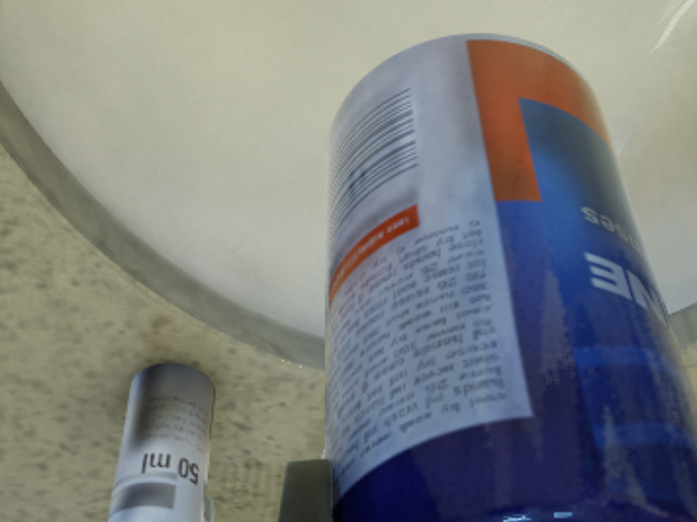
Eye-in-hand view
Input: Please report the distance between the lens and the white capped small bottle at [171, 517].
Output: 36.7 centimeters
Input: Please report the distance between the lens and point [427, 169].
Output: 17.9 centimeters
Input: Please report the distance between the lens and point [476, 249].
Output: 16.1 centimeters
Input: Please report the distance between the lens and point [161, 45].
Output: 40.7 centimeters
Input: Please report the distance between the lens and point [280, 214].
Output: 44.7 centimeters
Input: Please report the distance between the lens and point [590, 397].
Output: 14.0 centimeters
